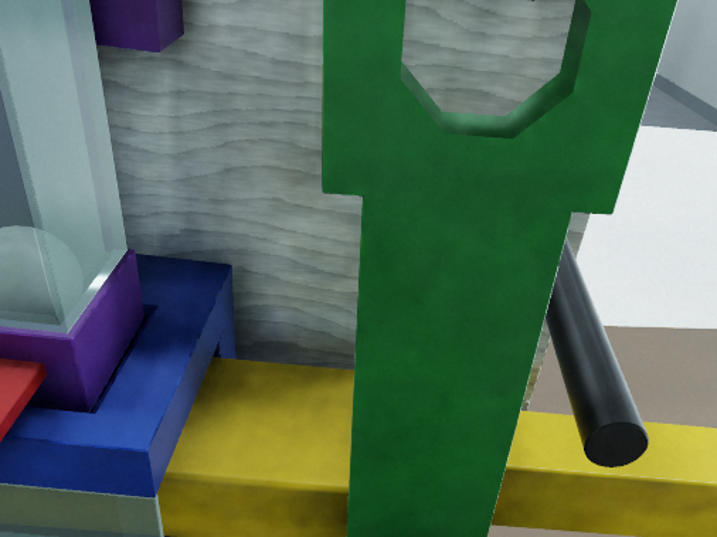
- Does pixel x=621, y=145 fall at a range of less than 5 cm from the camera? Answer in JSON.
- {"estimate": false}
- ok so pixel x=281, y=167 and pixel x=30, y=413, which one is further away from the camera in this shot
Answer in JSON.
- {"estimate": "pixel x=281, y=167"}
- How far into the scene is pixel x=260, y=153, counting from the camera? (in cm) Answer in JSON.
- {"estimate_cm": 15}
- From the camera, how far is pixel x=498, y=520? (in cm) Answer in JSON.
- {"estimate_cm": 14}
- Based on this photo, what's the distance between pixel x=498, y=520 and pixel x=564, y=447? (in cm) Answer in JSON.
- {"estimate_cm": 2}
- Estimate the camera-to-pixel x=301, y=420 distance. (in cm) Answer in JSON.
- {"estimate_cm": 14}
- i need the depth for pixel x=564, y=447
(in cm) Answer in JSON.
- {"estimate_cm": 14}
